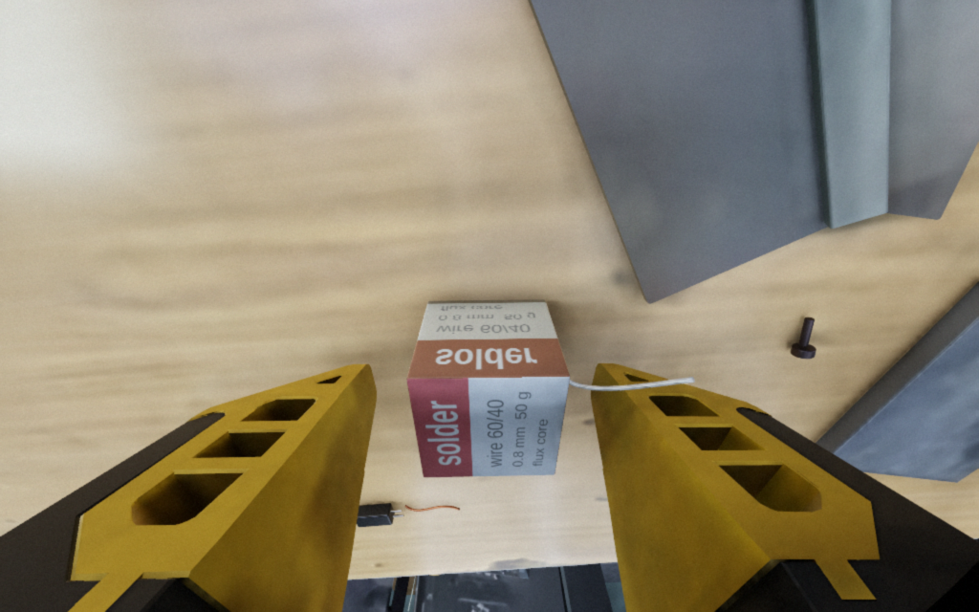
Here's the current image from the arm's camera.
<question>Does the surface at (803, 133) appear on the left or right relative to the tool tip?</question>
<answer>right</answer>
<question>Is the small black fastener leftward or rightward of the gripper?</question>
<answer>right</answer>
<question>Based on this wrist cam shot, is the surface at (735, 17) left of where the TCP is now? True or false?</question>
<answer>False.</answer>
